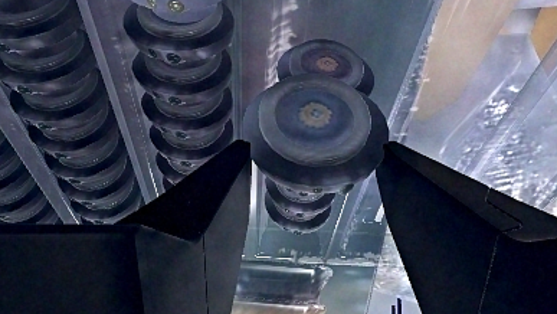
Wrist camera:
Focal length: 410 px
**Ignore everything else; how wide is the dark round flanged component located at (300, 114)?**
About 3.5 cm.

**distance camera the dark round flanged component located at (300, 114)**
It's 11.0 cm away.

